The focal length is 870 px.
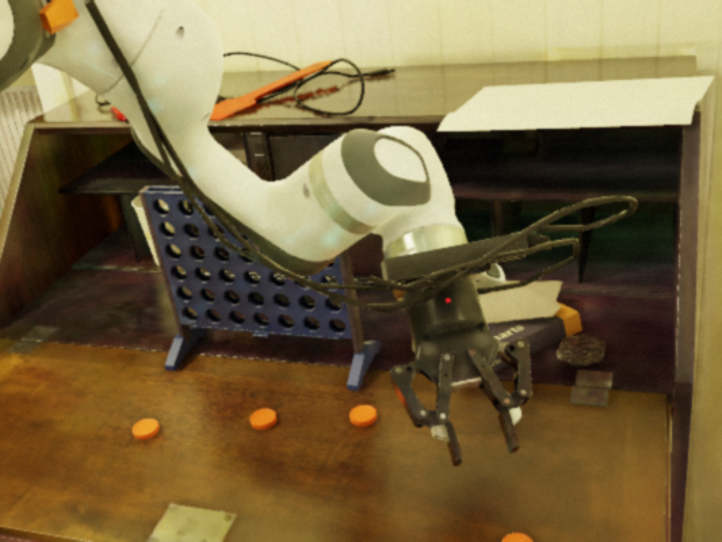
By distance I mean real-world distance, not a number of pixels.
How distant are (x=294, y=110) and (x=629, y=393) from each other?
61.5 cm

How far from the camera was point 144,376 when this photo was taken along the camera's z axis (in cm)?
115.4

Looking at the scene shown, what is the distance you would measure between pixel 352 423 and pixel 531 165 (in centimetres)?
50.9

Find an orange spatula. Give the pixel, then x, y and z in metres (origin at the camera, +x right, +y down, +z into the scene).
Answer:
[249,99], at (-0.169, -0.260, 1.317)

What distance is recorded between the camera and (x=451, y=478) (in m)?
0.92

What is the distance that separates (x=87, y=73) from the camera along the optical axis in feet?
2.27

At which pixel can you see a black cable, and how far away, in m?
[290, 87], 1.327 m

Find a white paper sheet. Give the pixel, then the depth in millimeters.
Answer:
(585, 102), 1144 millimeters

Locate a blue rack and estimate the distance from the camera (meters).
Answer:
(272, 289), 1.076 meters

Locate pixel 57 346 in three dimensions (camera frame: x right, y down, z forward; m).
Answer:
(-0.438, 0.109, 1.246)

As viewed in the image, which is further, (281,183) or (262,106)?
(262,106)

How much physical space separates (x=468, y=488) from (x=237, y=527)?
24.2cm

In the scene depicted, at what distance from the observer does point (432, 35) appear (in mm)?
1417

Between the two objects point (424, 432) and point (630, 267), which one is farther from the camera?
point (630, 267)

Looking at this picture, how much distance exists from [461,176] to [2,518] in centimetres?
76.0

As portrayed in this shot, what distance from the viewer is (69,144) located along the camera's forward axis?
1459 mm

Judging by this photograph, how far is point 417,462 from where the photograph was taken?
946 mm

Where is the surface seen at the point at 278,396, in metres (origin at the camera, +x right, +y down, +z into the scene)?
(-0.103, 0.156, 1.079)

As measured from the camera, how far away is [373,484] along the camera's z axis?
0.93 meters

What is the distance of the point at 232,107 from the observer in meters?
1.30
